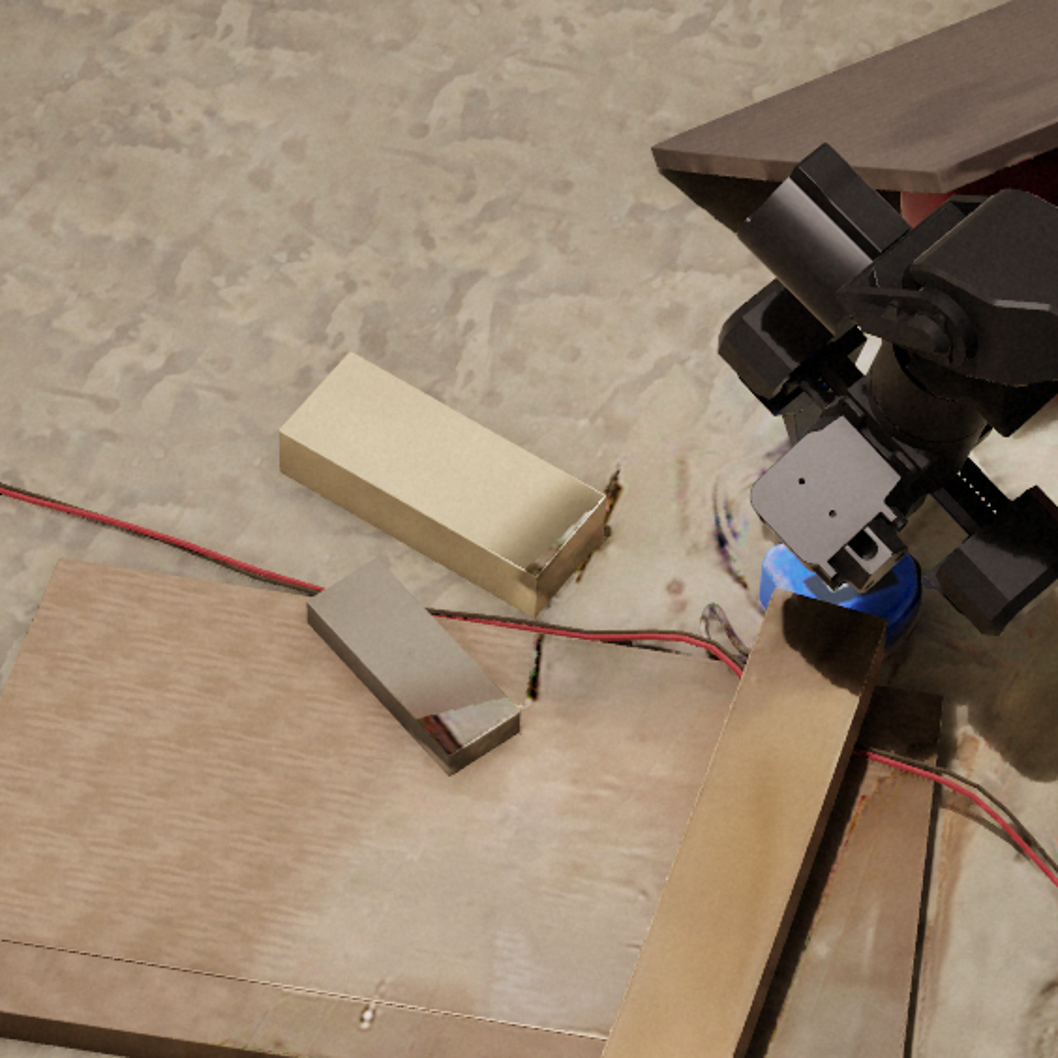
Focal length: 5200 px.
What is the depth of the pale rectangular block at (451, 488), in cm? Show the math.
Physical span ≈ 15.6 cm
Edges: (303, 403), (581, 563)
Span in pixels = √((581 − 303)² + (563 − 403)²) = 321 px
Distance = focal length × physical span / span in pixels = 5200 × 15.6 / 321 = 252.7 cm
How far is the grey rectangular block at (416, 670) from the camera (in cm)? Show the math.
Physical span ≈ 11.2 cm
Edges: (336, 582), (490, 750)
Span in pixels = √((490 − 336)² + (750 − 582)²) = 228 px
Distance = focal length × physical span / span in pixels = 5200 × 11.2 / 228 = 255.4 cm
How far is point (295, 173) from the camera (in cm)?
261.9
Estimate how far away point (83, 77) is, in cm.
264.6
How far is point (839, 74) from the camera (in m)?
2.651
